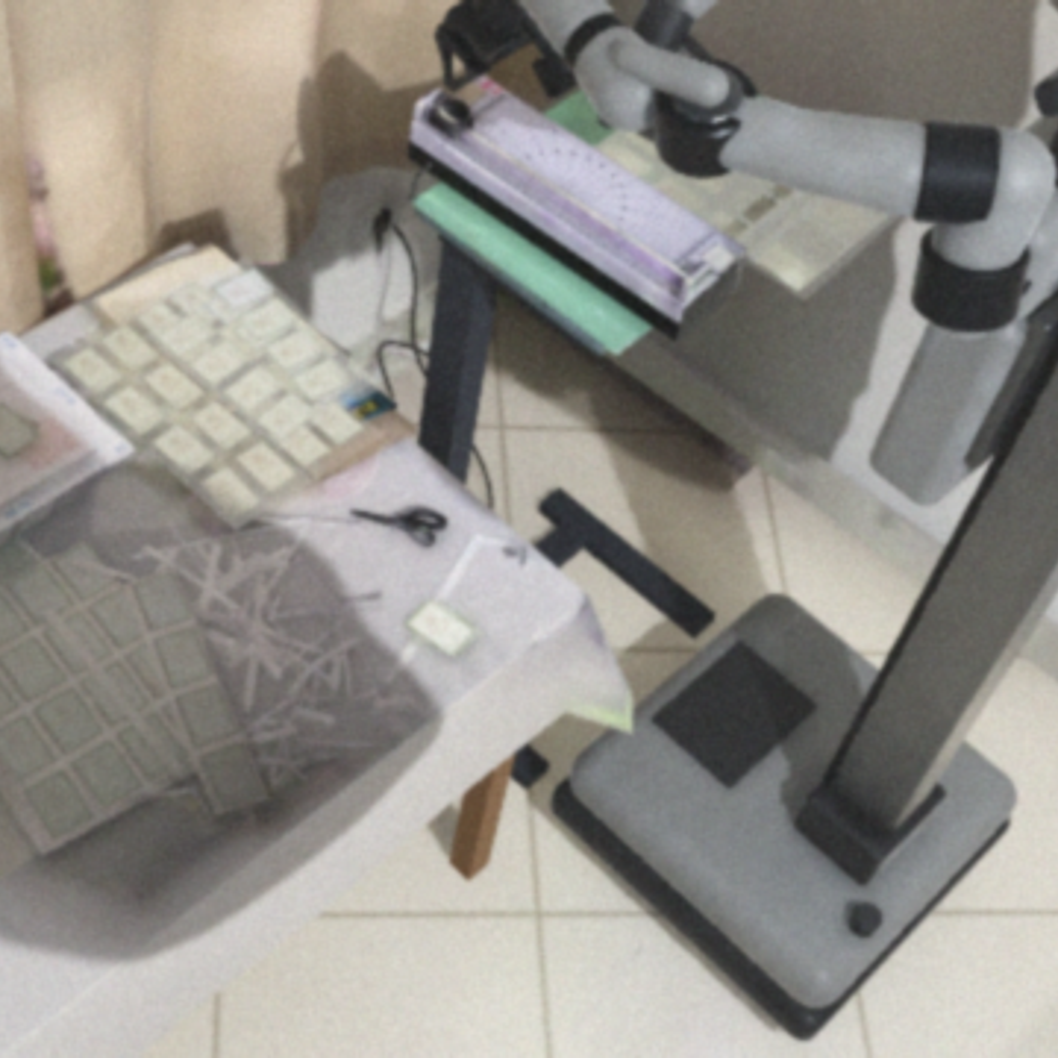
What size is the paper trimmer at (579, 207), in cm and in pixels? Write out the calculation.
True size ≈ 40.6 cm
Opposite edges: (418, 100), (722, 302)
Size in the image = √((722 - 418)² + (302 - 100)²) = 365 px
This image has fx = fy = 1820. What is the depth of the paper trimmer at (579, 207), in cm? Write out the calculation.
Distance from the camera = focal length · true size / size in the image = 1820 · 40.6 / 365 = 202.4 cm
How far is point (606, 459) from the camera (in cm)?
309.9
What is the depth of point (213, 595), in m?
2.026
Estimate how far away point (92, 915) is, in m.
1.789
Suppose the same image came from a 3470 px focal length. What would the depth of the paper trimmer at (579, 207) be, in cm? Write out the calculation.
Distance from the camera = focal length · true size / size in the image = 3470 · 40.6 / 365 = 386.0 cm
